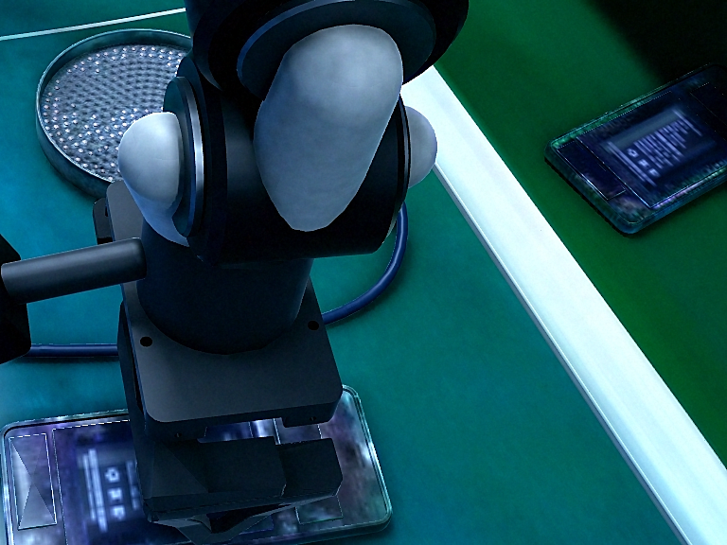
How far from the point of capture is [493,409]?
22.71 inches

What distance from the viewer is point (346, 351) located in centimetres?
58.0

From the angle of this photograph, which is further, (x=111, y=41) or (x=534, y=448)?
(x=111, y=41)

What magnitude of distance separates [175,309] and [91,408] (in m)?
0.169

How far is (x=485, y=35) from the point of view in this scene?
29.21 inches

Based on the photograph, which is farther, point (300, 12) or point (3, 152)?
point (3, 152)

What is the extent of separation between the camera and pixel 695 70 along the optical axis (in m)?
0.749

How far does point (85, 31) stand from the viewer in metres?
0.679

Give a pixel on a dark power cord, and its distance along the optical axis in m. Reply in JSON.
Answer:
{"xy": [389, 272], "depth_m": 0.602}

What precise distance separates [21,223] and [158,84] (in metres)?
0.116

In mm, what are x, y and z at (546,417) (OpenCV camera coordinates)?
(89, 70, 580)

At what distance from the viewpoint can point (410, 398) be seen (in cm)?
57.1

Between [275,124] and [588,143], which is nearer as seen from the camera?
[275,124]

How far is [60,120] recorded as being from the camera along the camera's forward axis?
622 millimetres

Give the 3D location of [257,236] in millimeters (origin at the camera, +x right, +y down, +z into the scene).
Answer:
(-27, -9, 301)

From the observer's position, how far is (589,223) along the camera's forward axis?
0.660 metres

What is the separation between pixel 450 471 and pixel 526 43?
311 mm

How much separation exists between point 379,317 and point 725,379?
0.180 metres
